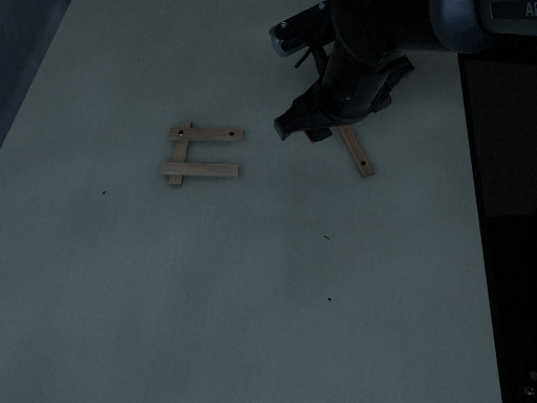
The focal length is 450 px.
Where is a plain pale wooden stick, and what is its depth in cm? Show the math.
Location: (224, 170)
Edges: (160, 168), (239, 170)
Apparent size = √((239 − 160)² + (170 − 168)²) = 79 px
Real size ≈ 11.0 cm
Depth = focal length × real size / apparent size = 450 × 11.0 / 79 = 62.7 cm
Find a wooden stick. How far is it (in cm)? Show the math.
Location: (186, 133)
Edges: (169, 133), (243, 135)
Apparent size = √((243 − 169)² + (135 − 133)²) = 74 px
Real size ≈ 10.9 cm
Depth = focal length × real size / apparent size = 450 × 10.9 / 74 = 66.3 cm
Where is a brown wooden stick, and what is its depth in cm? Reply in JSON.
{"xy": [346, 136], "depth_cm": 63.1}
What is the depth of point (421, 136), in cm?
62.7
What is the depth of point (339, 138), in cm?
64.1
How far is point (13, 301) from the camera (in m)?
0.57
